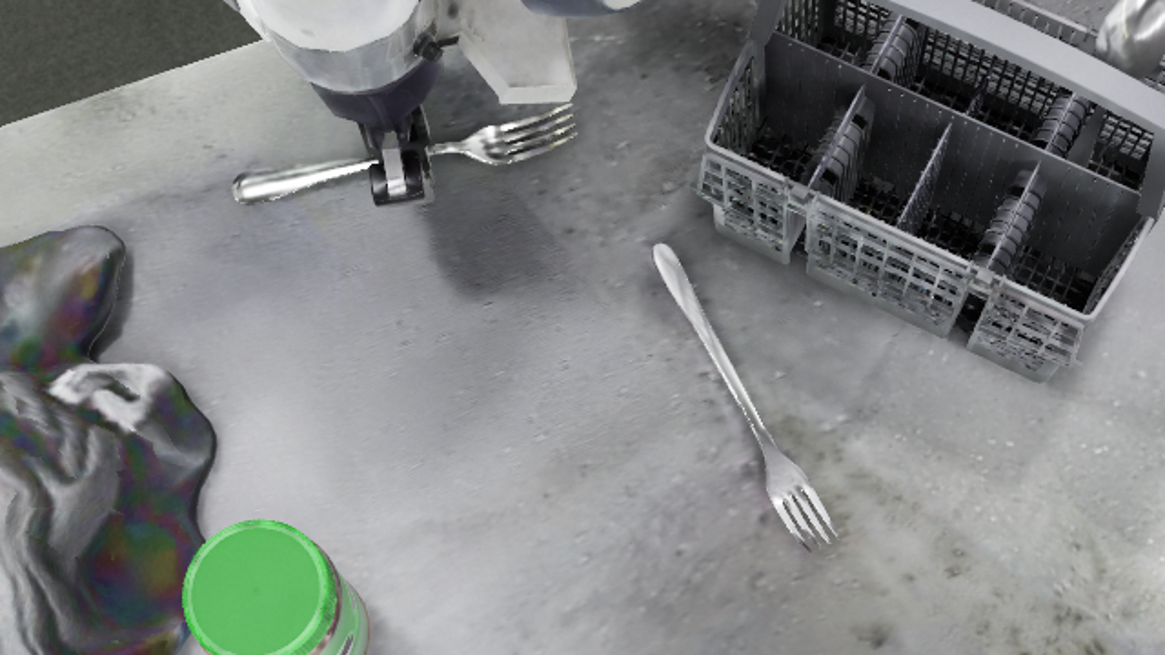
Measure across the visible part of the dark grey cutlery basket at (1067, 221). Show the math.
True size ≈ 23.2 cm
Edges: (741, 51), (1143, 240)
Size in pixels = √((1143 - 741)² + (240 - 51)²) = 444 px
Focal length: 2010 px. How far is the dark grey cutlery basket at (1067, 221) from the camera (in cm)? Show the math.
Depth = focal length × true size / size in pixels = 2010 × 23.2 / 444 = 105.0 cm
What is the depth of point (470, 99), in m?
1.183
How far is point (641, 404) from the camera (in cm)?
111.6
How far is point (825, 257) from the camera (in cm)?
108.8
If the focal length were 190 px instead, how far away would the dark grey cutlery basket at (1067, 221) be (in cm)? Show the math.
Depth = focal length × true size / size in pixels = 190 × 23.2 / 444 = 9.9 cm
